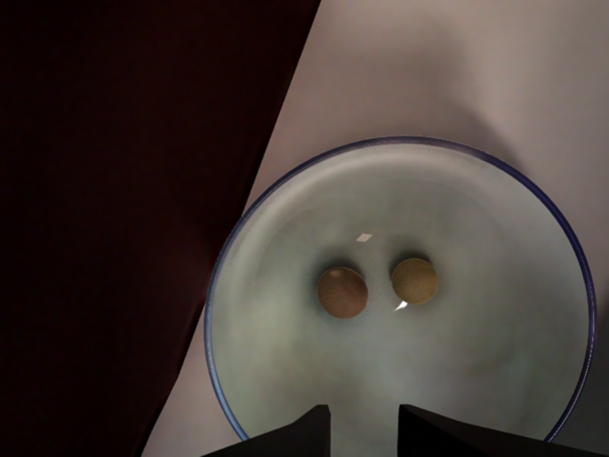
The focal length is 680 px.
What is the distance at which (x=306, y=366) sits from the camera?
293mm

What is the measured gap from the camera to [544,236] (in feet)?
0.800

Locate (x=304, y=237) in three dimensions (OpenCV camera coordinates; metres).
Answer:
(0.000, 0.004, 0.287)

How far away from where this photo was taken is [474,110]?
0.971ft

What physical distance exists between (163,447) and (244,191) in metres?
0.127

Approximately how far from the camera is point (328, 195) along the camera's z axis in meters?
0.276

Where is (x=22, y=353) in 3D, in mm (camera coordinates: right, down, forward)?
(-131, 58, 316)

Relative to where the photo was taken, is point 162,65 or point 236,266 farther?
point 162,65

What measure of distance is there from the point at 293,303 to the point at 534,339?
3.91 inches

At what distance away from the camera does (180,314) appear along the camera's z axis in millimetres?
313

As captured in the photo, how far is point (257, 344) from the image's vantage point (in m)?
0.276

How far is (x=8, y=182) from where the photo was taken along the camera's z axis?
0.997 feet

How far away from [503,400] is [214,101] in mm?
173

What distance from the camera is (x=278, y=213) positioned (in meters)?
0.261

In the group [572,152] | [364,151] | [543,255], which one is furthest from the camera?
[572,152]

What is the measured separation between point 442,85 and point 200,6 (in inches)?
4.30

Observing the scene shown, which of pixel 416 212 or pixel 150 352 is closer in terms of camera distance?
pixel 416 212

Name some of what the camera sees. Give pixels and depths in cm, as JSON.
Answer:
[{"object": "small reddish-brown ball", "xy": [348, 290], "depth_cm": 28.0}]
